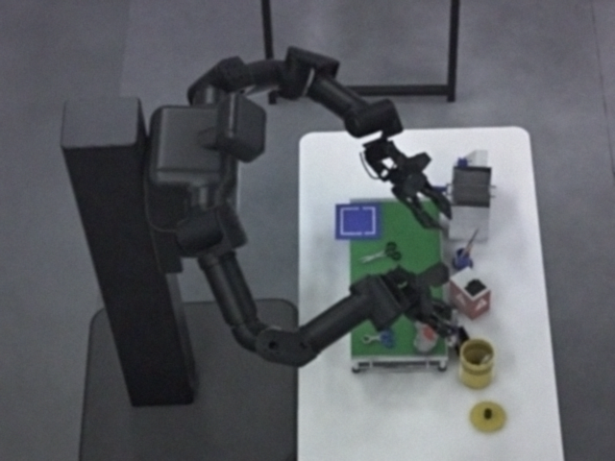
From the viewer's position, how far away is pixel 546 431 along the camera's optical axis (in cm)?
419.6

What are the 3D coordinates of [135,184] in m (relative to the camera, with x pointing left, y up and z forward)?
(0.405, 0.108, 4.066)

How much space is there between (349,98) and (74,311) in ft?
4.979

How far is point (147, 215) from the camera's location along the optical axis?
4115mm

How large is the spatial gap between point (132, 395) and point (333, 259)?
717 millimetres

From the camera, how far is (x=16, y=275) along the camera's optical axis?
5567 millimetres

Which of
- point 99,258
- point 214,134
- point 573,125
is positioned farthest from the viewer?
point 573,125

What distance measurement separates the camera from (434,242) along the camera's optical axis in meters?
4.489

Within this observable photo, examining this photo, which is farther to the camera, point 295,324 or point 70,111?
point 295,324

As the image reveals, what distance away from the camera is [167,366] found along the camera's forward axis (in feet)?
15.360

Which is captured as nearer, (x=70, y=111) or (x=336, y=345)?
(x=70, y=111)

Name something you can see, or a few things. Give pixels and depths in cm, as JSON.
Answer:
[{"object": "cover", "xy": [487, 415], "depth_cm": 420.1}, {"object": "tub", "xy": [485, 374], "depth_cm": 423.2}]

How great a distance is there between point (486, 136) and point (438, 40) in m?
1.436

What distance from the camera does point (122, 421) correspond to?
482.0 centimetres

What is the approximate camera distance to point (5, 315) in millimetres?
5466

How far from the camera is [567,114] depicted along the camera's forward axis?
5930 mm

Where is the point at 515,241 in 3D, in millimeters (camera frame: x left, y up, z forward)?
(-552, -29, 4568)

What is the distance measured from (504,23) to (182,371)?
2171 millimetres
